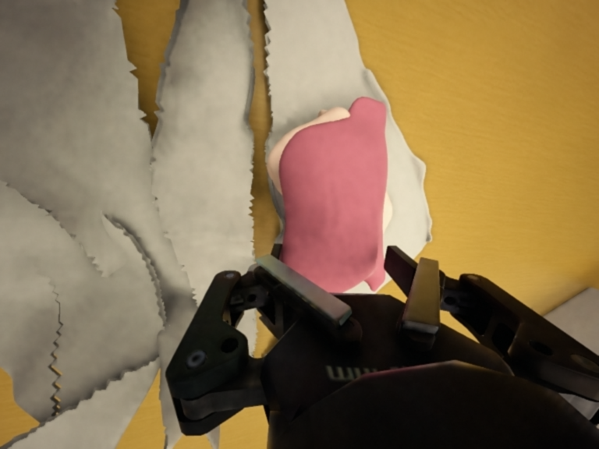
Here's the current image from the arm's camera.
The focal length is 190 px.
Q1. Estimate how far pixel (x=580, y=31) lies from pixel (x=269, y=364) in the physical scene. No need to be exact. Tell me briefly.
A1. 0.53 m or so.

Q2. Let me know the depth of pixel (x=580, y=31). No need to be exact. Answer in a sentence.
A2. Pixel (x=580, y=31) sits about 0.26 m away.

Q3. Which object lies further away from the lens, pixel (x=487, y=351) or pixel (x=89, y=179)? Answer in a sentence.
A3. Pixel (x=89, y=179) sits farther back.

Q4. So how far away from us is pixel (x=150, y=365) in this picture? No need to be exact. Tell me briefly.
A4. 0.15 m or so.

